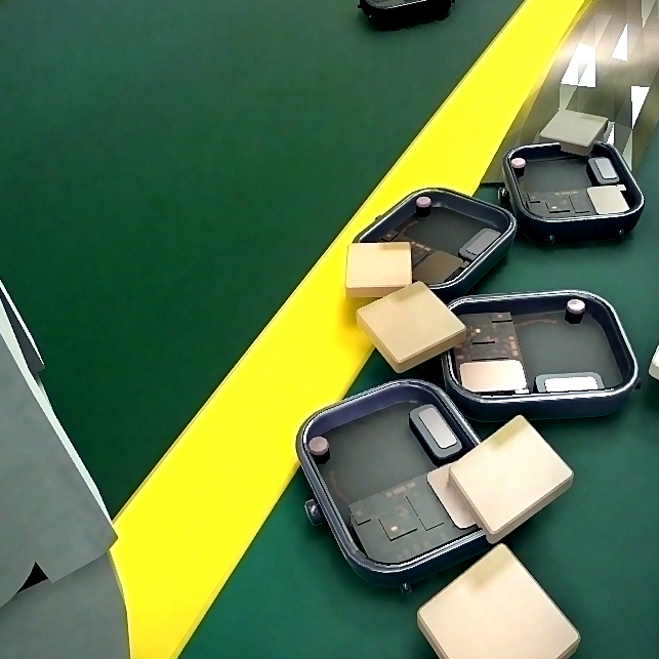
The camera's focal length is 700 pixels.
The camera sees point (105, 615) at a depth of 7 cm.
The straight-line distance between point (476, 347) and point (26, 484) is 14 cm.
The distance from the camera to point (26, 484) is 5 cm.
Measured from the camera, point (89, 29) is 41 cm away.
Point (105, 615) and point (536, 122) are 23 cm apart.
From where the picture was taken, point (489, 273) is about 21 cm away.
